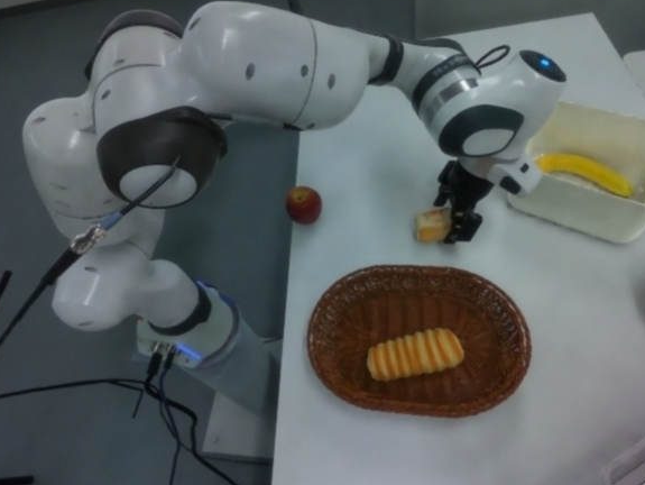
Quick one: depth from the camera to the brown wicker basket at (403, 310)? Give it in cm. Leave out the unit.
75.8

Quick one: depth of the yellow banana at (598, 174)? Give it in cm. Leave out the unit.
80.2

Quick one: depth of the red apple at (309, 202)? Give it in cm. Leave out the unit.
85.2

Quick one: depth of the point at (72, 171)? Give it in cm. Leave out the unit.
42.8

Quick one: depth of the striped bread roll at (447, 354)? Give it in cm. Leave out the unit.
66.0

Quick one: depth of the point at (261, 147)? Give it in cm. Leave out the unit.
220.7

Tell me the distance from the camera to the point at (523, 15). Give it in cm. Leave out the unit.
167.5

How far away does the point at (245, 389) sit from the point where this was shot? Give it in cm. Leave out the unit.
111.9

